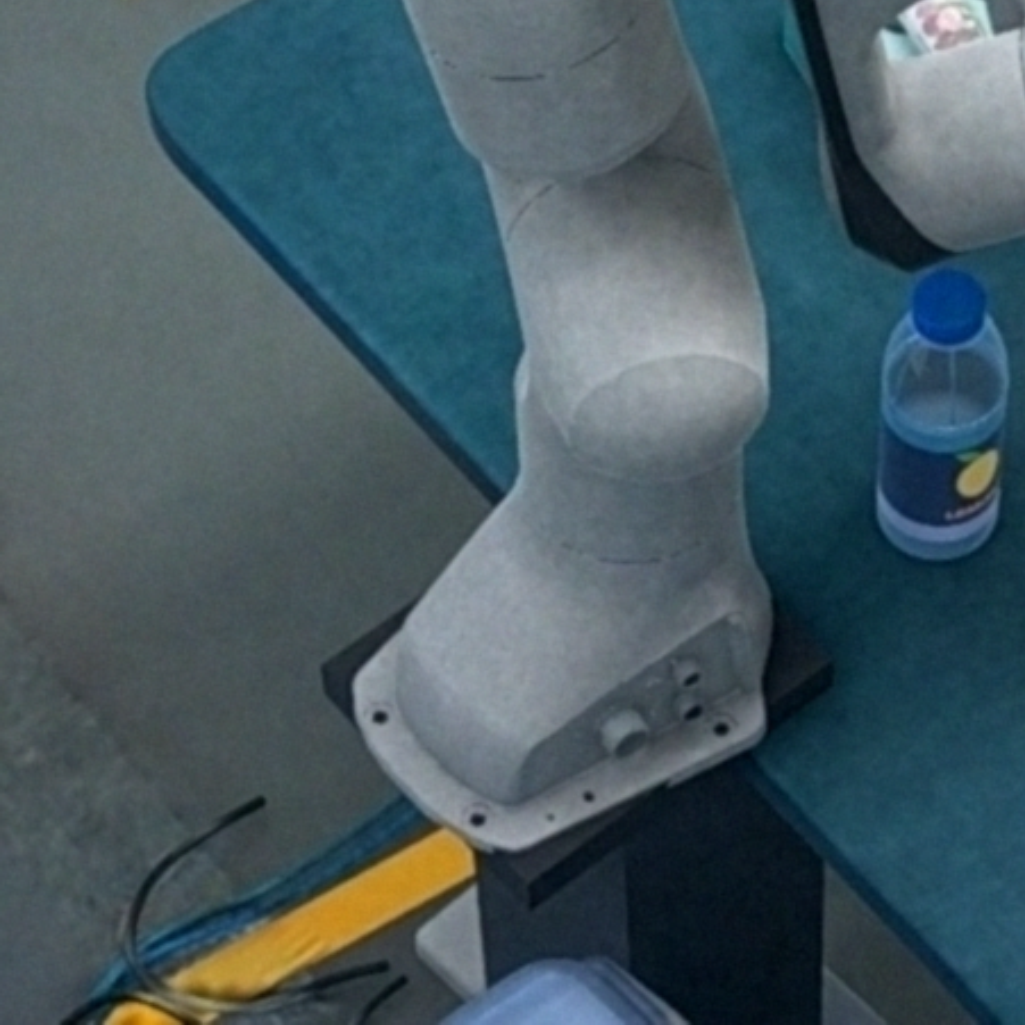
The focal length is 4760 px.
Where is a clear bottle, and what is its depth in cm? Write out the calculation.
Location: (926, 453)
Endpoints: (879, 432), (1002, 438)
Apparent size = √((1002 - 879)² + (438 - 432)²) = 123 px
Actual size ≈ 6.4 cm
Depth = focal length · actual size / apparent size = 4760 · 6.4 / 123 = 247.7 cm
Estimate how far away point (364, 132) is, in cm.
270.8
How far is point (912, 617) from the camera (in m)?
2.510
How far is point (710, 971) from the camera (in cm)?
264.3
